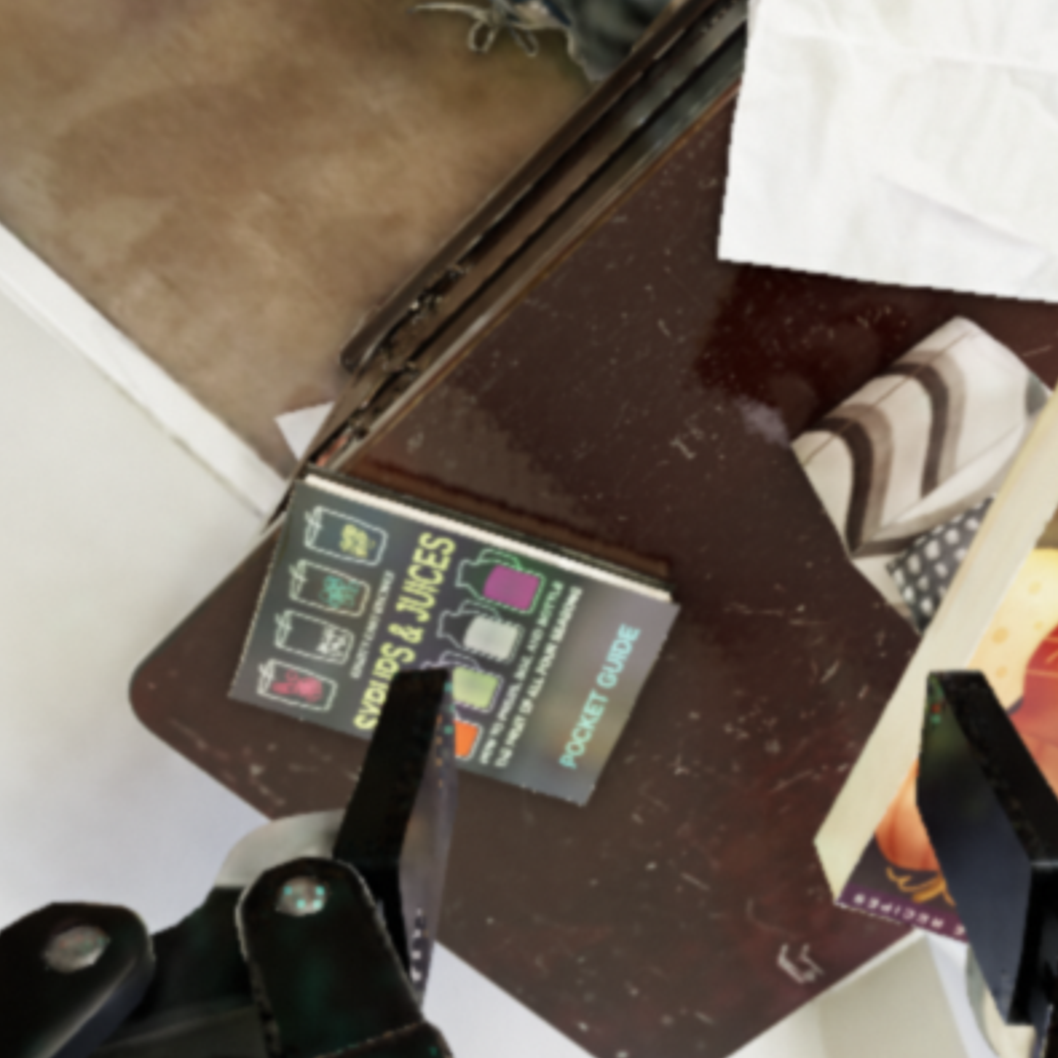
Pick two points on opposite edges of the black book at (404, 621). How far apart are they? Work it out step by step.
Actual span: about 21.6 cm
Endpoints: (265, 578), (637, 695)
Apparent span = sqrt((637 - 265)^2 + (695 - 578)^2) = 390 px
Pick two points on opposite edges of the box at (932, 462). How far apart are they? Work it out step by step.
Actual span: about 11.5 cm
Endpoints: (846, 548), (1028, 367)
Apparent span = sqrt((1028 - 846)^2 + (548 - 367)^2) = 257 px
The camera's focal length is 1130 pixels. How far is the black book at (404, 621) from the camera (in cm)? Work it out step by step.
Distance = focal length * actual span / apparent span = 1130 * 21.6 / 390 = 62.6 cm
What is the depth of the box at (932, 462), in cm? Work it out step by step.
Distance = focal length * actual span / apparent span = 1130 * 11.5 / 257 = 50.6 cm
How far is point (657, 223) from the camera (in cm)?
57.0
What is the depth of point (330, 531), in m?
0.598
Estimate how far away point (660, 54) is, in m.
1.148
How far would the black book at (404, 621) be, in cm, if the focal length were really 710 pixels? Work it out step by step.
Distance = focal length * actual span / apparent span = 710 * 21.6 / 390 = 39.3 cm
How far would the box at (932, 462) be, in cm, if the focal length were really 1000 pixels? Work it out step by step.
Distance = focal length * actual span / apparent span = 1000 * 11.5 / 257 = 44.7 cm
